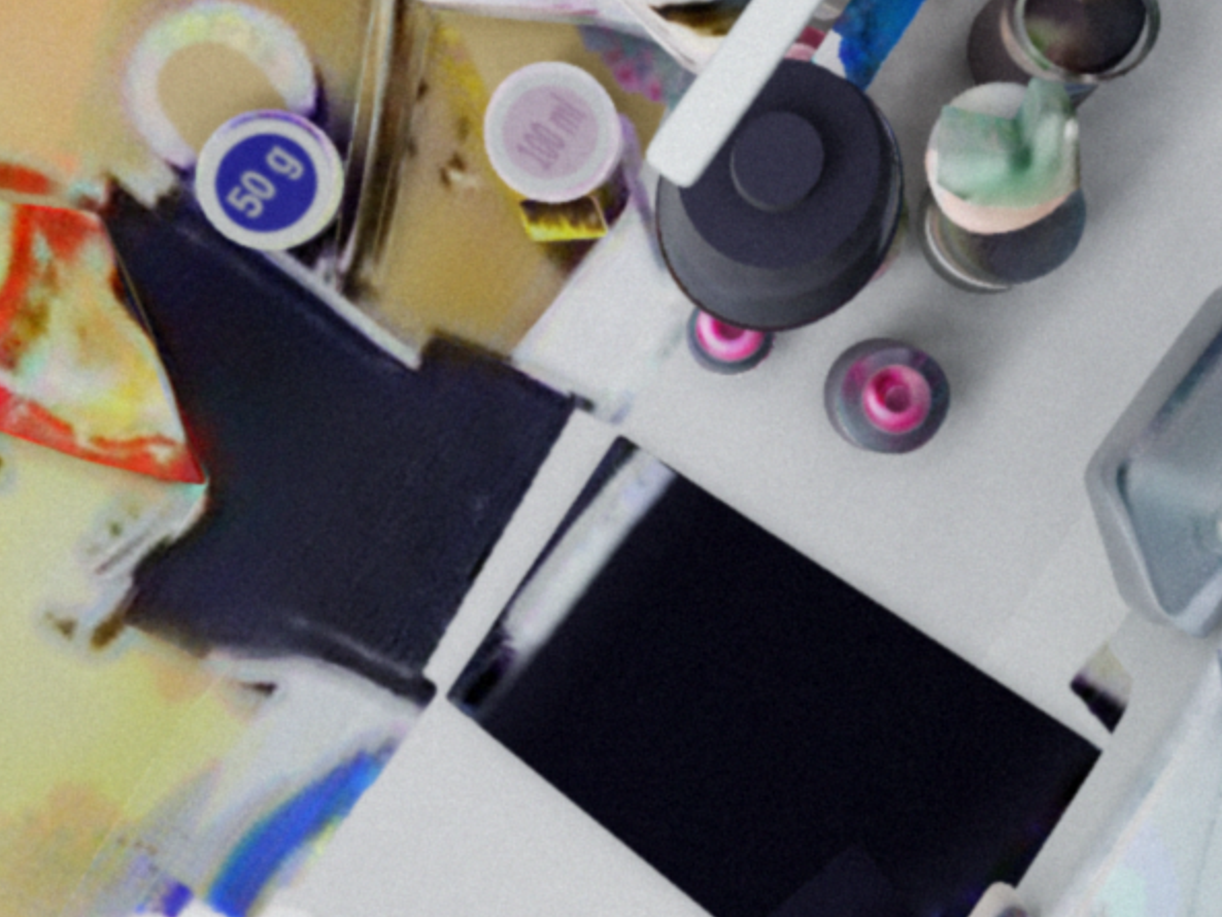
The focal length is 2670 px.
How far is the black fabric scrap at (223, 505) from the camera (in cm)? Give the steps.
Actual size ≈ 16.4 cm
Edges: (153, 638), (330, 305)
Size in pixels = √((330 − 153)² + (638 − 305)²) = 377 px
Distance from the camera = focal length × actual size / size in pixels = 2670 × 16.4 / 377 = 116.1 cm
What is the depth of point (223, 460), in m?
1.183
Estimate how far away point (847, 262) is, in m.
0.840
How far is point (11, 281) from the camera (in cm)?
116.7
